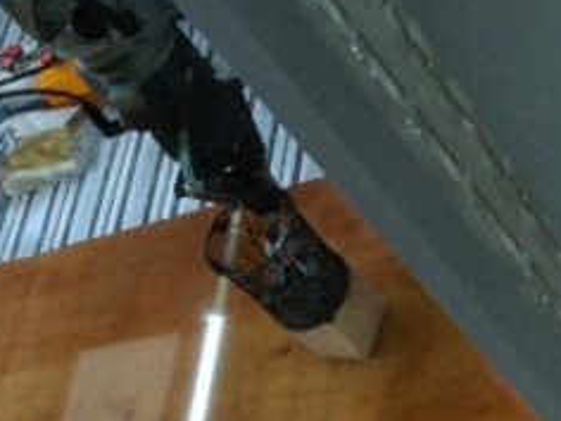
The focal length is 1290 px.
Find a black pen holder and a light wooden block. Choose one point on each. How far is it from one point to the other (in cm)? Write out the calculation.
Black pen holder: pixel (319, 293), depth ≈ 110.4 cm
Light wooden block: pixel (324, 341), depth ≈ 116.5 cm
Gap across the image ≈ 4.5 cm
Depth gap = 116.5 - 110.4 = 6.1 cm
Distance = √(gap across the image² + depth gap²) = √(4.5² + 6.1²) = 7.6 cm
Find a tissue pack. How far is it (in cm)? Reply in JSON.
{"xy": [34, 153], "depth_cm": 158.0}
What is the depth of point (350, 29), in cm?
59.1
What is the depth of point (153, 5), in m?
0.87
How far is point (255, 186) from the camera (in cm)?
107.7
